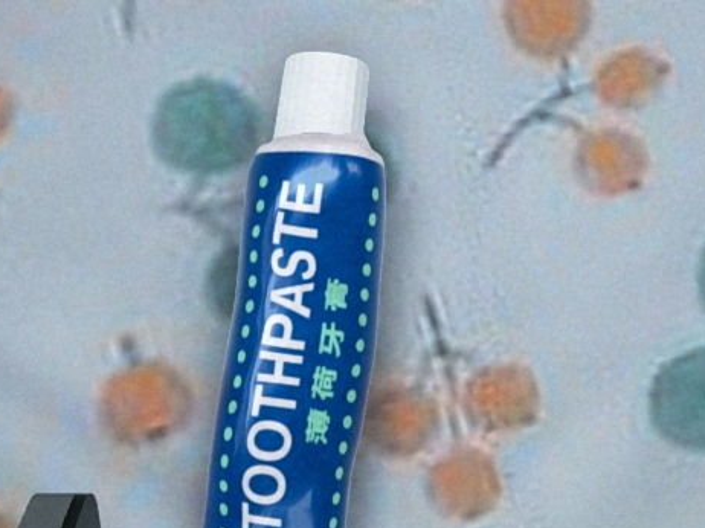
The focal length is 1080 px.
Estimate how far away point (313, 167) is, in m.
0.279
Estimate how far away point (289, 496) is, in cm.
27.0
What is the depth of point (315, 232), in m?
0.277
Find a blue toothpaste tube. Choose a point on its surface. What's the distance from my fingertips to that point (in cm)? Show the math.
Where the fingertips would meet: pixel (434, 517), depth ≈ 14.3 cm
Blue toothpaste tube: pixel (315, 399), depth ≈ 27.4 cm
Ahead = object depth - fingertip depth = 27.4 - 14.3 = 13.1 cm
Right of the fingertips ≈ -2.2 cm
Down from the fingertips ≈ -0.1 cm
Straight-line distance = sqrt(ahead^2 + right^2 + down^2) = sqrt(13.1^2 + (-2.2)^2 + (-0.1)^2) = 13.3 cm
